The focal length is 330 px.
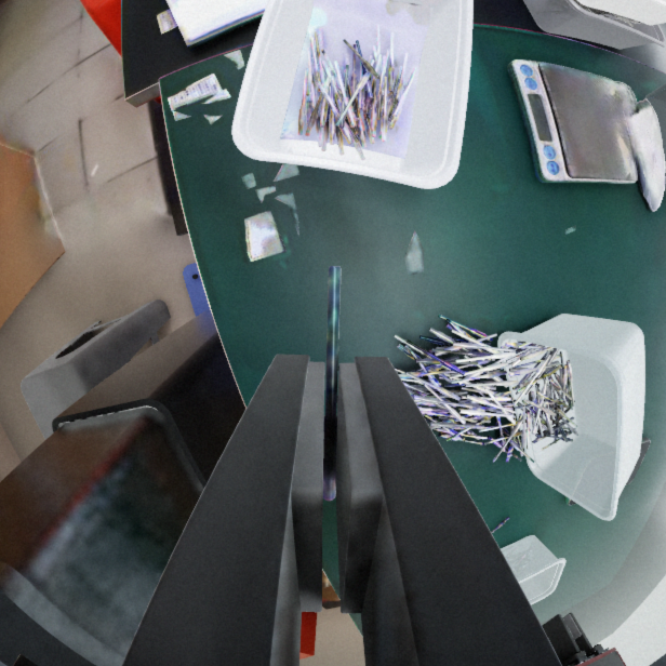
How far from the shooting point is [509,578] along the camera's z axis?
0.017 metres

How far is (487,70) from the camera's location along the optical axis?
0.586 feet

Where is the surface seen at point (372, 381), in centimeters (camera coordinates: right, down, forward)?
(0.6, 0.8, 5.2)

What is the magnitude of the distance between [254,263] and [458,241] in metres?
0.145

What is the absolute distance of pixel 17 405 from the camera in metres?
1.078

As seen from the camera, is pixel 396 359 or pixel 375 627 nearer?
pixel 375 627

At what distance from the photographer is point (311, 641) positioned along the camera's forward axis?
3.426ft

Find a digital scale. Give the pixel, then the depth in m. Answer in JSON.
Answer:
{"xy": [581, 117], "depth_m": 0.172}

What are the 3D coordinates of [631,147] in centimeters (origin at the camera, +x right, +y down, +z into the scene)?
(27.4, -17.1, 17.6)

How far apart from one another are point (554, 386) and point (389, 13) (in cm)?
32.9

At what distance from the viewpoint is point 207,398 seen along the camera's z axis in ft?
1.029

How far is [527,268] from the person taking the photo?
0.734ft

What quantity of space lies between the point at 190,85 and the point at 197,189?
0.280ft

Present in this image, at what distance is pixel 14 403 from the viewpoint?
3.525ft

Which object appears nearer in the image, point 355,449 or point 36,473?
point 355,449

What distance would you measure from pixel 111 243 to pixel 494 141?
1149 mm

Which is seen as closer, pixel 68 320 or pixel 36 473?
pixel 36 473

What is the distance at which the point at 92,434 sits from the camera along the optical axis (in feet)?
0.683
